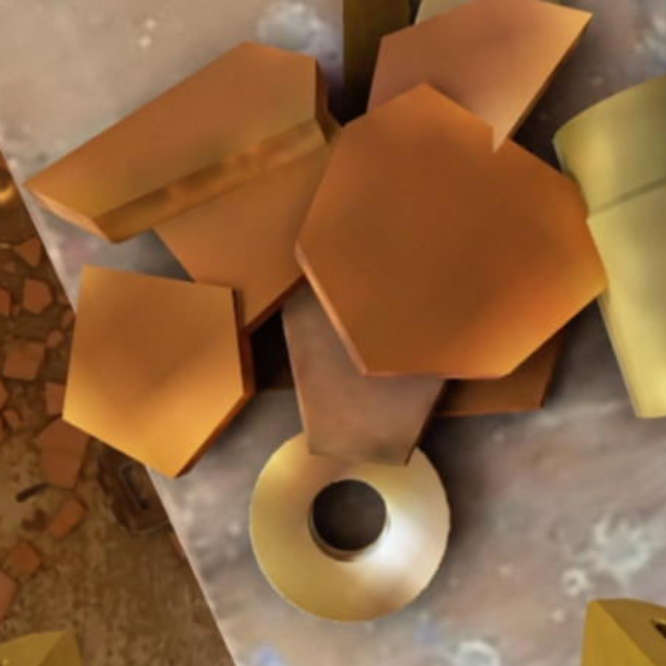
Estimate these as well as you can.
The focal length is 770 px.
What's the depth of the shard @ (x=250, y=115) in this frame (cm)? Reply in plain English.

The depth of the shard @ (x=250, y=115) is 17.4 cm.

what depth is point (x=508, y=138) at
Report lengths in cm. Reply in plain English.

Measured from the camera, point (x=508, y=138) is 17.2 cm away.

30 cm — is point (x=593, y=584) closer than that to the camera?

yes

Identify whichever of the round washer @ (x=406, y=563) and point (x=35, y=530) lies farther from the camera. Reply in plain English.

Of the round washer @ (x=406, y=563) and point (x=35, y=530), the one farther from the camera is point (x=35, y=530).

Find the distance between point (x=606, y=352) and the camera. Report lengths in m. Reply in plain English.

From the viewpoint of this photo, point (x=606, y=352) is 0.191 m away.

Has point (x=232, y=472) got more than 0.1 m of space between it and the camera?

yes

